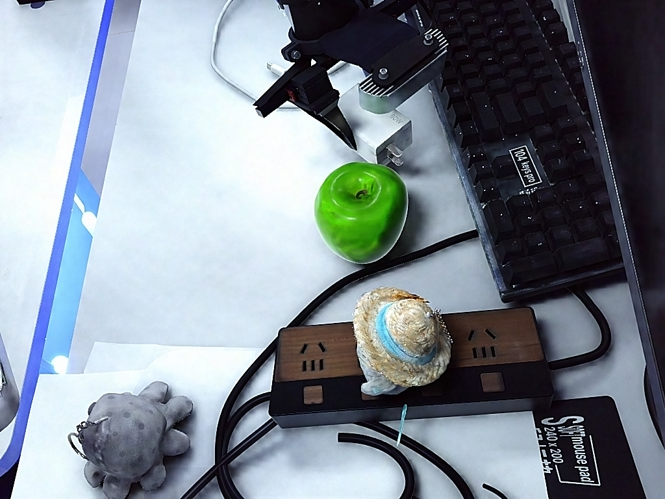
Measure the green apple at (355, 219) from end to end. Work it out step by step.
Physical size ≈ 8.1 cm
Edge pixels: (343, 258), (375, 163)
Size in the image = √((375 - 343)² + (258 - 163)²) = 100 px
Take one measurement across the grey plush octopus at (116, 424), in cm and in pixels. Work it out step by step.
Physical size ≈ 6.7 cm
Edge pixels: (90, 404), (163, 459)
Size in the image = √((163 - 90)² + (459 - 404)²) = 91 px
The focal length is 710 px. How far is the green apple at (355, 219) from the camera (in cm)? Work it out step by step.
Depth = focal length · physical size / size in the image = 710 · 8.1 / 100 = 57.5 cm
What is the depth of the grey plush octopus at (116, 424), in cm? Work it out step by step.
Depth = focal length · physical size / size in the image = 710 · 6.7 / 91 = 52.3 cm
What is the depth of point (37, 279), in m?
0.664
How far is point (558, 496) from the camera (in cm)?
48.4
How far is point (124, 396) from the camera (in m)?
0.522
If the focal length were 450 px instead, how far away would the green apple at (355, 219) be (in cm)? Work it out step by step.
Depth = focal length · physical size / size in the image = 450 · 8.1 / 100 = 36.5 cm
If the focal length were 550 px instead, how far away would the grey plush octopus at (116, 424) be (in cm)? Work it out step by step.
Depth = focal length · physical size / size in the image = 550 · 6.7 / 91 = 40.5 cm
